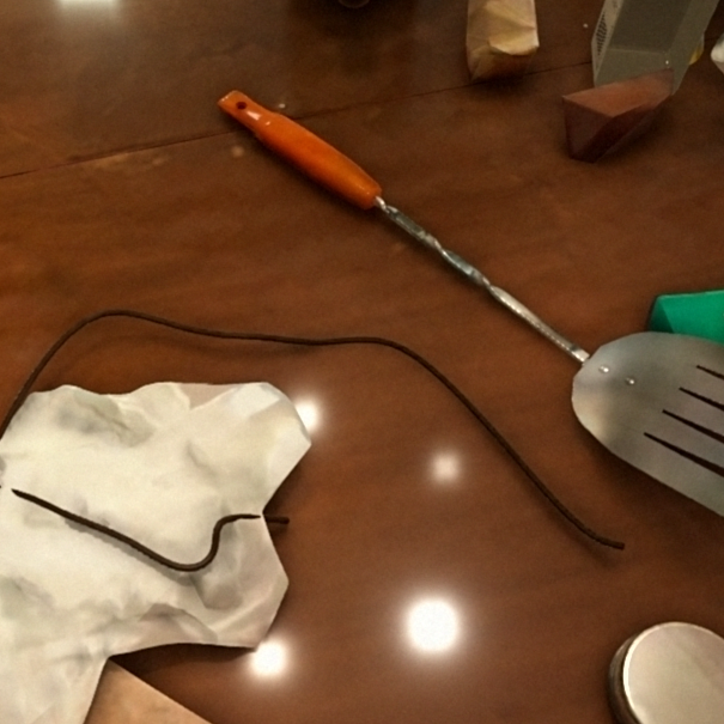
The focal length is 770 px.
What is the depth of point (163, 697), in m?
0.24
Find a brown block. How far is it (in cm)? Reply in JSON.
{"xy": [591, 110], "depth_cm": 36.1}
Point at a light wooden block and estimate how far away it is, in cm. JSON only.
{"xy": [511, 16], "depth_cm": 38.7}
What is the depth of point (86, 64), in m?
0.41
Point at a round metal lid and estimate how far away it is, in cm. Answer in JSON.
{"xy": [661, 693], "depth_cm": 24.0}
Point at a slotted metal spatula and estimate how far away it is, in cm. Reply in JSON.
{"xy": [609, 383], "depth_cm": 30.4}
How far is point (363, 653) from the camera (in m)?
0.26
